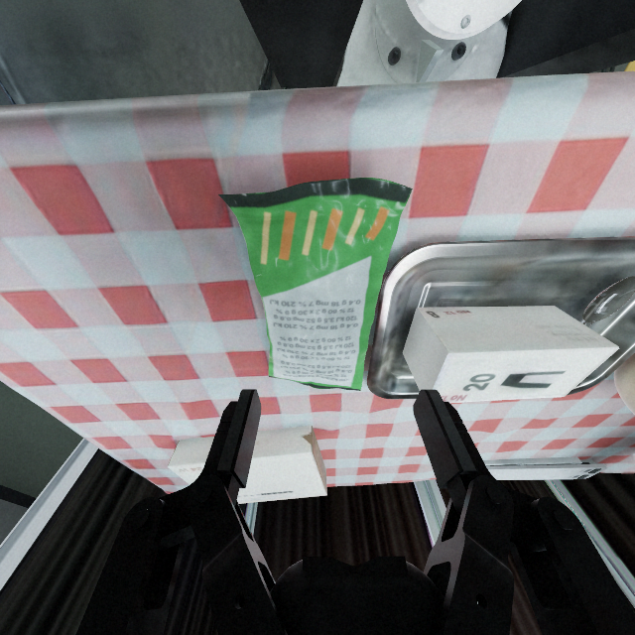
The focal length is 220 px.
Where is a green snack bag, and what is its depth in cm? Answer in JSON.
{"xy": [328, 227], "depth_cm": 12.1}
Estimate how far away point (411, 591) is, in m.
0.062
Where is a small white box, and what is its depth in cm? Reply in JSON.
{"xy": [555, 366], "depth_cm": 16.4}
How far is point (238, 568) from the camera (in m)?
0.061
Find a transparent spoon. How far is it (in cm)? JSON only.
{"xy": [617, 300], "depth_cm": 19.1}
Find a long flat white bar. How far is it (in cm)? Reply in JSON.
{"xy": [524, 471], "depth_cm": 41.1}
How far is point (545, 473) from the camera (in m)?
0.419
